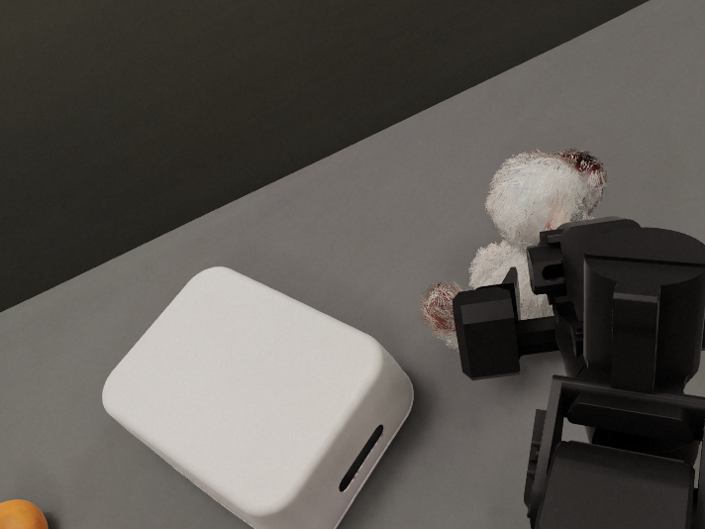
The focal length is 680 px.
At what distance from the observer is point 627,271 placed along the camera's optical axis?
12.02 inches

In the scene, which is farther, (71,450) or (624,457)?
(71,450)

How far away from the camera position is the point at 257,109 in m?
1.65

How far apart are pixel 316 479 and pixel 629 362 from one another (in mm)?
367

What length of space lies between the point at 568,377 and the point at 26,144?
1.49 metres

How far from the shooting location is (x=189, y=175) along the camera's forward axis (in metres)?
1.72

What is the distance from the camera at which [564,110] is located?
0.85 metres

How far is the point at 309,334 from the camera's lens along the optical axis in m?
0.68

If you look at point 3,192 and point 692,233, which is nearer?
point 692,233

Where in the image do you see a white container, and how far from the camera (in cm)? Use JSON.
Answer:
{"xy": [261, 356], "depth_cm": 68.0}

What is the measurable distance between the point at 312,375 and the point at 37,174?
1202 millimetres

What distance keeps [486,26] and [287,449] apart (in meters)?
1.35

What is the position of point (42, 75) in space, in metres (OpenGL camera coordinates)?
(-0.624, 0.381, -1.448)

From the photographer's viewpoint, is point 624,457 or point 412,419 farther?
point 412,419

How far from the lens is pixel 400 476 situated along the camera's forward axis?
0.66 metres

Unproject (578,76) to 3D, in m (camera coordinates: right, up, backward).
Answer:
(0.298, 0.247, -0.880)

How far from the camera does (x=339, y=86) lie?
65.71 inches

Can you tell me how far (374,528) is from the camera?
63.5cm
